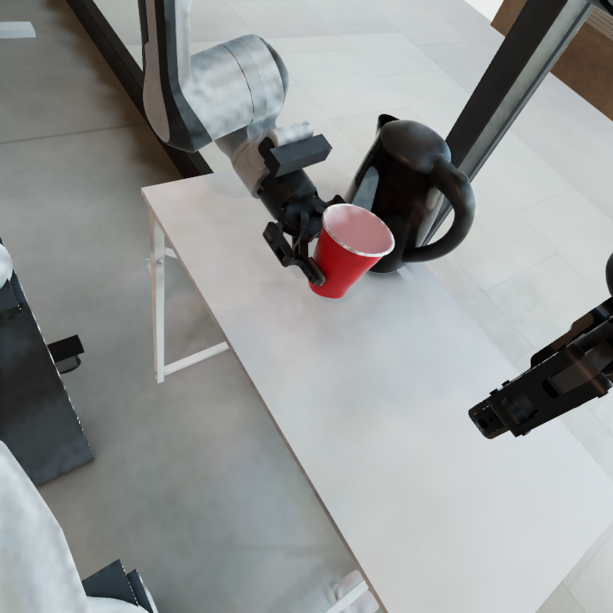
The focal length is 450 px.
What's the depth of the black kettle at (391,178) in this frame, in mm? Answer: 643
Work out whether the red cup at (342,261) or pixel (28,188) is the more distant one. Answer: pixel (28,188)
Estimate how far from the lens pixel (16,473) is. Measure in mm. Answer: 171
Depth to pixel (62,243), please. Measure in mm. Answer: 1508
